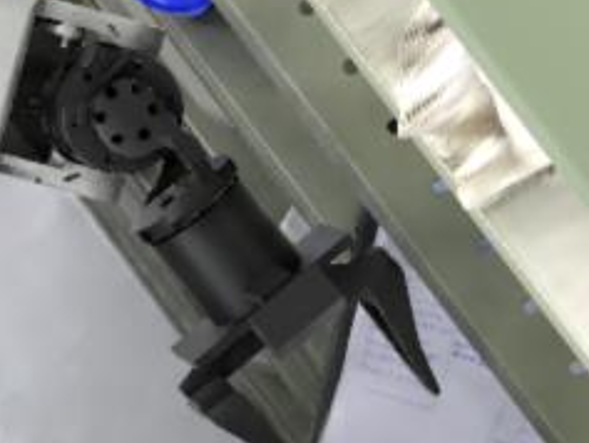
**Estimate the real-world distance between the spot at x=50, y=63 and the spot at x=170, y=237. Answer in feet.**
0.4

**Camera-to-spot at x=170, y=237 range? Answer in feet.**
6.7

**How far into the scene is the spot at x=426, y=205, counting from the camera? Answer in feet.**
7.0

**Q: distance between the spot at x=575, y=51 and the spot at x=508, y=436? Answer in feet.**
2.5

